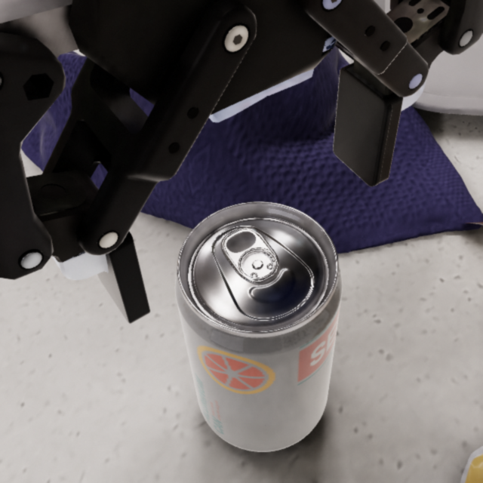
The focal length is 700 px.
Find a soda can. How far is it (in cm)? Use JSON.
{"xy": [229, 266], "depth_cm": 23.6}
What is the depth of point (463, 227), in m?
0.365
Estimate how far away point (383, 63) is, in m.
0.178
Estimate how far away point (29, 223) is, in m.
0.149
